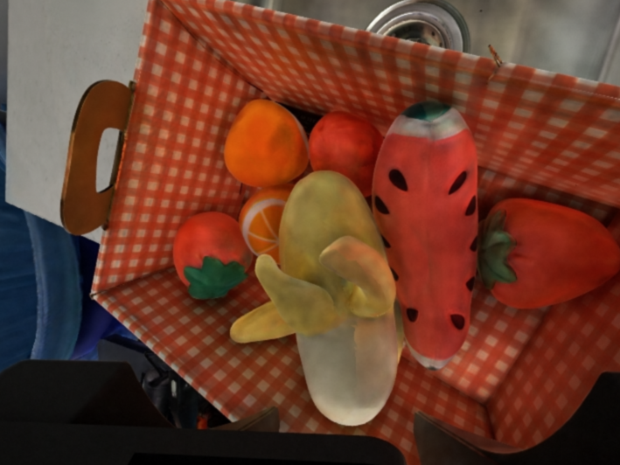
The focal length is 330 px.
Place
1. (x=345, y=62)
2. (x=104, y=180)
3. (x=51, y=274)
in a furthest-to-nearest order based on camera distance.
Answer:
1. (x=51, y=274)
2. (x=104, y=180)
3. (x=345, y=62)

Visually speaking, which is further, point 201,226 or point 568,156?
point 201,226

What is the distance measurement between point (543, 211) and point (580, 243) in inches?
0.75

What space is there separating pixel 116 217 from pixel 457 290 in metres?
0.19

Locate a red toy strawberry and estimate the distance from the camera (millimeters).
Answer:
(224, 259), 196 millimeters

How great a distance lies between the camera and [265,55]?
0.16 metres

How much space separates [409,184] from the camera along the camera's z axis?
0.14 m

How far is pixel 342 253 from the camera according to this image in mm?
119

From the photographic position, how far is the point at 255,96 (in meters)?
0.22

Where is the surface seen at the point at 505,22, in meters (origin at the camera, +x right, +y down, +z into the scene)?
(0.180, -0.194, 0.300)

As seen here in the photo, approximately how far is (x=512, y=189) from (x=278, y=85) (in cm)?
14.5

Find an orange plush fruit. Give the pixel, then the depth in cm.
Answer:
(248,156), 18.8 cm

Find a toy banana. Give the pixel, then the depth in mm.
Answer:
[355, 341], 153 mm

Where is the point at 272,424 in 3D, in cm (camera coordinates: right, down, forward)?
(-1.5, 7.8, 13.2)

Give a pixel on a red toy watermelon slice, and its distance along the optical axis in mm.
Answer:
[426,249], 154 mm

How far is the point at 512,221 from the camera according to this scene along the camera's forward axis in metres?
0.15

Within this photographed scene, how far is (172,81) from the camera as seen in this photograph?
7.02 inches

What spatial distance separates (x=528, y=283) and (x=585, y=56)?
0.26 metres

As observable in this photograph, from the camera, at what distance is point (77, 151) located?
14.3 centimetres

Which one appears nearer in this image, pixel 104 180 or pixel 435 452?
pixel 435 452

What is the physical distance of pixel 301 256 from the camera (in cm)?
16.4
